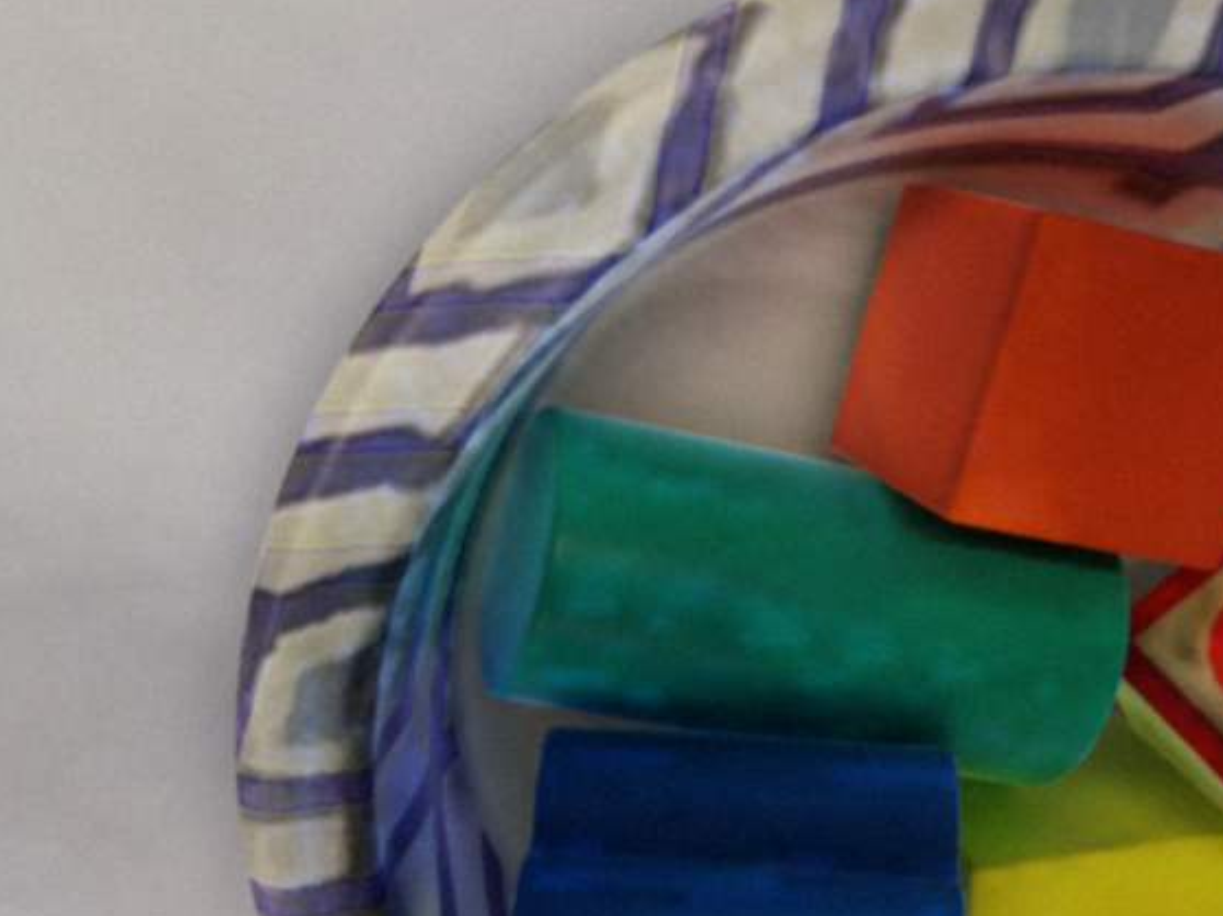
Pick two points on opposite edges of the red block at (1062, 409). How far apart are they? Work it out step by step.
True span ≈ 2.9 cm
Edge pixels: (1031, 536), (1108, 223)
Span in pixels = √((1108 − 1031)² + (536 − 223)²) = 322 px
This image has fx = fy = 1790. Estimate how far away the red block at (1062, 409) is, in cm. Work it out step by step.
Depth = focal length × true span ÷ span in pixels = 1790 × 2.9 ÷ 322 = 16.1 cm
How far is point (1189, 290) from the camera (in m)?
0.163
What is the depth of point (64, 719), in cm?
19.9
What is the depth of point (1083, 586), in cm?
17.8
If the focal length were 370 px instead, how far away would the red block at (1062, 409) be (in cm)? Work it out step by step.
Depth = focal length × true span ÷ span in pixels = 370 × 2.9 ÷ 322 = 3.3 cm
